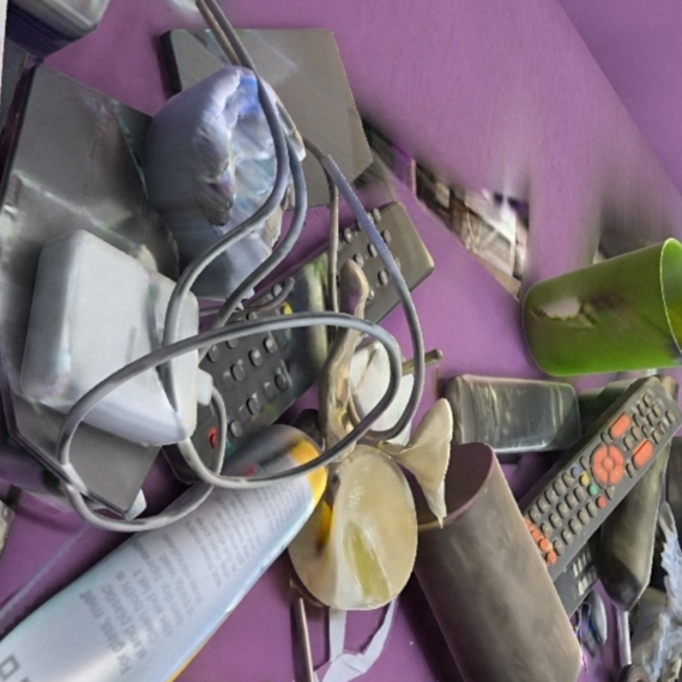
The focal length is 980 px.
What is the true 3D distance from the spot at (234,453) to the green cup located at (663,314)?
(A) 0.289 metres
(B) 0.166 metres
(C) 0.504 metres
(A)
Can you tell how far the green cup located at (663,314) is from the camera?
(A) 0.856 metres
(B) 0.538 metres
(B)
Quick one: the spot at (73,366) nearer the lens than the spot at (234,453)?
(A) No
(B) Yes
(B)
